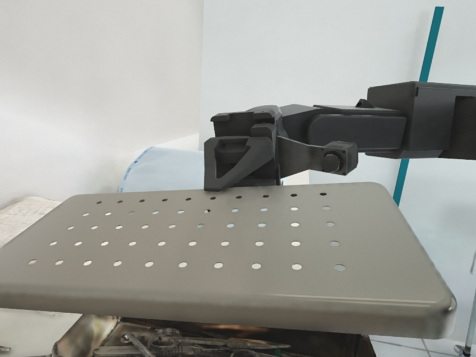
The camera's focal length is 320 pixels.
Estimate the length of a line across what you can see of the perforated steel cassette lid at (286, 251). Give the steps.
Physical size ≈ 25.7 cm
Edges: (20, 232), (433, 262)
Size in the image = √((433 - 20)² + (262 - 232)²) = 414 px
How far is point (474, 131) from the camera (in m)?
0.449
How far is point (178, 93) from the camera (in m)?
1.276
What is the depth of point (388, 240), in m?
0.166
